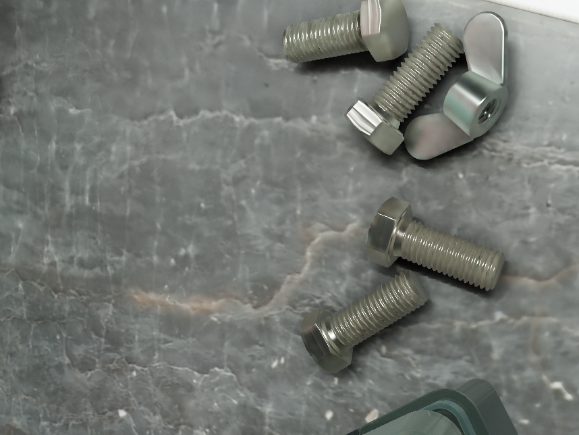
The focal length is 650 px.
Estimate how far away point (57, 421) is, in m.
0.326
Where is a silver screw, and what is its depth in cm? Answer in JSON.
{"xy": [364, 32], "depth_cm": 22.8}
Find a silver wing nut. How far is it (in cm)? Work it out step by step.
Position in the image: (470, 94)
Edge pixels: (432, 157), (507, 28)
Span in the image = √((507 - 432)² + (157 - 28)²) = 149 px
Actual span ≈ 5.0 cm
Depth = focal length × actual span / span in the image = 650 × 5.0 / 149 = 21.8 cm
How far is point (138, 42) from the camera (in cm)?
30.2
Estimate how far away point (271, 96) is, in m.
0.272
